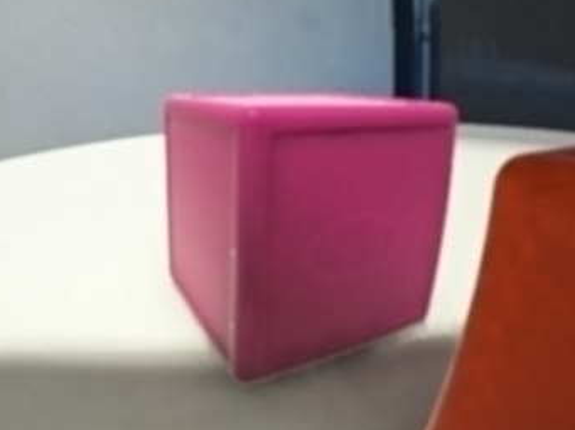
**Question:** How far away from the viewer does the pink block at (319, 243) sit?
**Answer:** 75 millimeters

**Question:** How far away from the viewer does the point at (83, 373) sit?
**Answer:** 74 millimeters

**Question:** How far away from the viewer does the point at (44, 370) sit?
**Answer:** 72 millimeters

**Question:** How far away from the viewer does the point at (128, 174) sit?
**Answer:** 241 millimeters

**Question:** How far away from the viewer does the point at (349, 169) sit?
**Answer:** 74 millimeters

**Question:** How far away from the viewer does the point at (353, 199) sit?
**Answer:** 76 millimeters

**Question:** So how much further back is the point at (307, 341) than the point at (535, 388), then?
**Answer:** 58 millimeters

